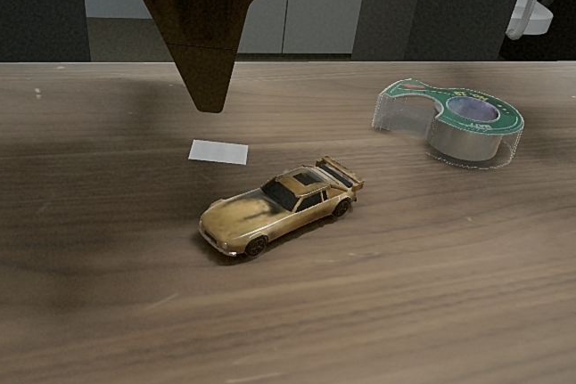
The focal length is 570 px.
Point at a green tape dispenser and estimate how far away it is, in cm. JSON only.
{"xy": [415, 111], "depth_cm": 32.6}
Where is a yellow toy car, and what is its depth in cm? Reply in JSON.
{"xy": [287, 195], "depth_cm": 24.6}
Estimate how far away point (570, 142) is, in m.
0.360
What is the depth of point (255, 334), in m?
0.204
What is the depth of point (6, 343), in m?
0.187
